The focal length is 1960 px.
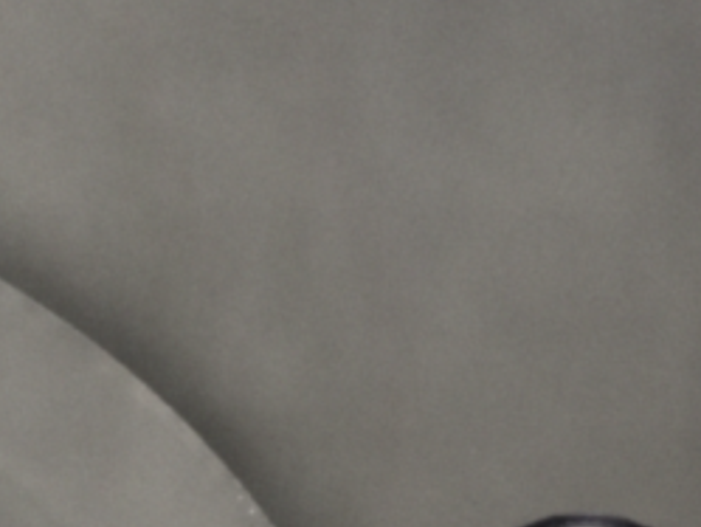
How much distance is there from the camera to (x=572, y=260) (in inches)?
9.13

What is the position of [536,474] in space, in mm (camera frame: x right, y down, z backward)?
(23, 27, -246)

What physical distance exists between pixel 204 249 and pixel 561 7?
0.171 ft

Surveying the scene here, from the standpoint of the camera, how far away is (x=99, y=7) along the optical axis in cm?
22.3

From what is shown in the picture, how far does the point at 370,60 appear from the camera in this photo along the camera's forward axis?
0.732 feet

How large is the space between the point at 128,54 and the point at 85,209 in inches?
0.81

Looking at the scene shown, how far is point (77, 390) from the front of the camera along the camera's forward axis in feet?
0.737

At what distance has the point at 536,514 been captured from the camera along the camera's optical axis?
0.815 ft

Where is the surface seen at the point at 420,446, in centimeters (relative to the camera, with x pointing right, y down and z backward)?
(0.9, 2.3, -24.5)

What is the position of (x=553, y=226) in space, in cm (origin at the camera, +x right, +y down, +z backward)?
(2.4, -0.4, -23.0)

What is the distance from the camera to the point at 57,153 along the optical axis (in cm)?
23.2

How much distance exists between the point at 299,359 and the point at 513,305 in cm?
2.7

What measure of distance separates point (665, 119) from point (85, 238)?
7.0cm

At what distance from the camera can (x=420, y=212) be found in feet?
0.758

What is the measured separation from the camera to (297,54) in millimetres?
224

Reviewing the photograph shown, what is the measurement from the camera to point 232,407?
0.804 feet
